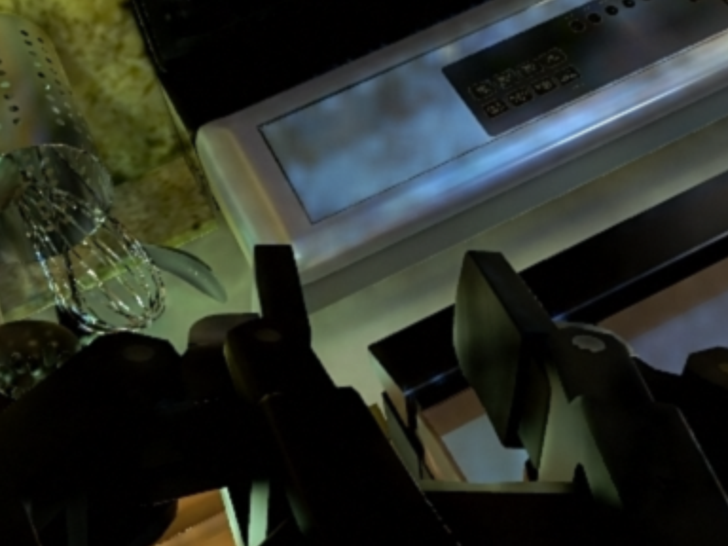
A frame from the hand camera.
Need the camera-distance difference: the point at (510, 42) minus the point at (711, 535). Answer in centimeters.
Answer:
66.5 cm more distance.
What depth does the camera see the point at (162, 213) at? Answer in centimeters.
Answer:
Around 86.8 cm.
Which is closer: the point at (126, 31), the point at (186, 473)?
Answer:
Going with the point at (186, 473).
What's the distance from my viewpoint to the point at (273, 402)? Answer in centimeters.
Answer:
10.1 cm or so.
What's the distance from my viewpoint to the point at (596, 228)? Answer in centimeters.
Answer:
About 84.0 cm from the camera.
